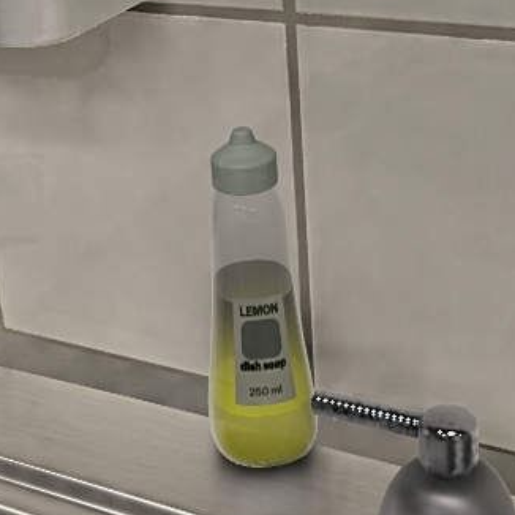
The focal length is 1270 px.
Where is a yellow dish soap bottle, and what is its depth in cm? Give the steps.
Position in the image: (248, 413)
Edges: (211, 330), (301, 323)
Apparent size = sqrt((301 - 211)^2 + (330 - 323)^2) = 90 px
True size: about 4.1 cm
Depth = focal length * true size / apparent size = 1270 * 4.1 / 90 = 57.9 cm
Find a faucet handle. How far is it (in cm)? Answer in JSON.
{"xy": [455, 457], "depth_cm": 50.3}
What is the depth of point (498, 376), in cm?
58.2
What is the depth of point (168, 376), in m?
0.691
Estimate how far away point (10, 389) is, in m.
0.685
